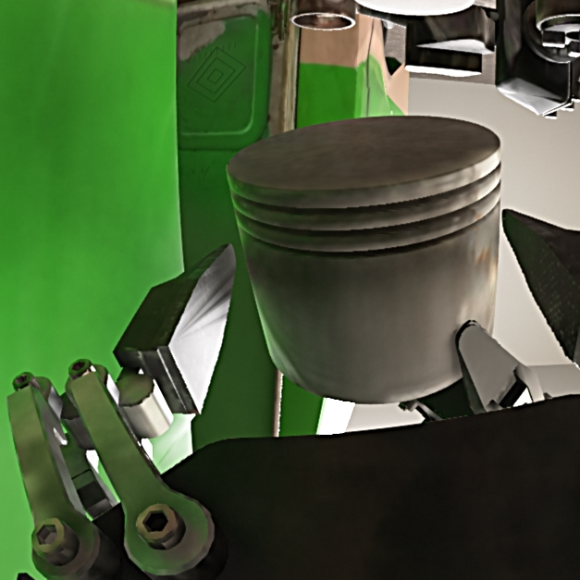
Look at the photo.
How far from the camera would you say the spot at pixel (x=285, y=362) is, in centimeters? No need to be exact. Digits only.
13
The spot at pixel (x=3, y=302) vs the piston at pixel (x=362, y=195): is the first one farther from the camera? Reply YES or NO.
YES
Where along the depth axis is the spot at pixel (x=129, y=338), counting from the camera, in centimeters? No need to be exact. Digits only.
9
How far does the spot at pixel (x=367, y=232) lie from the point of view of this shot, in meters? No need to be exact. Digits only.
0.09
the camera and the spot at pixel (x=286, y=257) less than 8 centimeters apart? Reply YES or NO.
NO
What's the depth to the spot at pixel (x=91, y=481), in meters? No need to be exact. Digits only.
0.08
